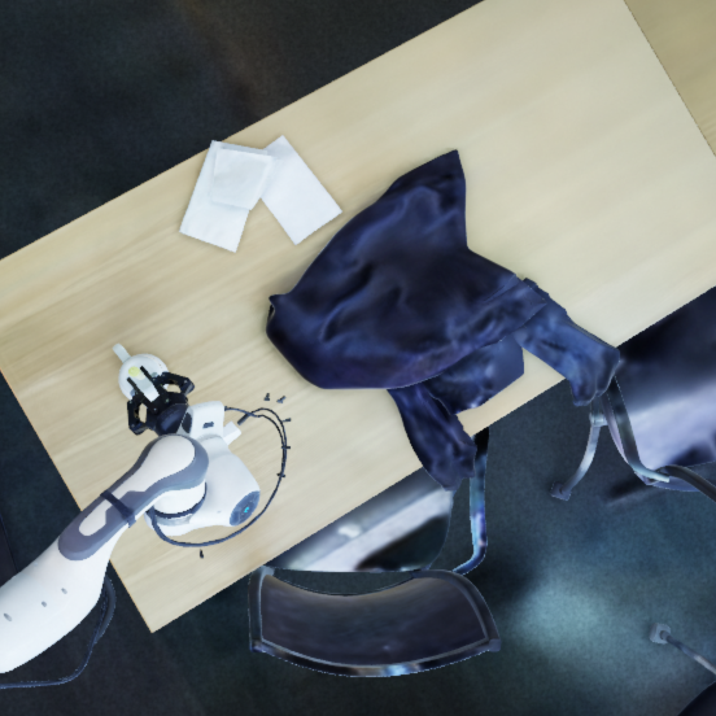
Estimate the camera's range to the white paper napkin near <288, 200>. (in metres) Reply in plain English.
From the viewpoint of this photo, the white paper napkin near <288, 200> is 1.93m away.
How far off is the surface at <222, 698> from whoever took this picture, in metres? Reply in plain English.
From where the picture was taken, the surface at <222, 698> is about 2.56m away.
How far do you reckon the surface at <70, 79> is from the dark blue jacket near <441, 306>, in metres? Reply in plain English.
The Euclidean distance from the surface at <70, 79> to the dark blue jacket near <441, 306> measures 1.37m.
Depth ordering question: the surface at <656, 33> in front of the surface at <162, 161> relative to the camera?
Yes.
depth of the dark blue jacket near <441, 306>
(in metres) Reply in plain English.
The z-distance from the camera to the dark blue jacket near <441, 306> is 1.89m.
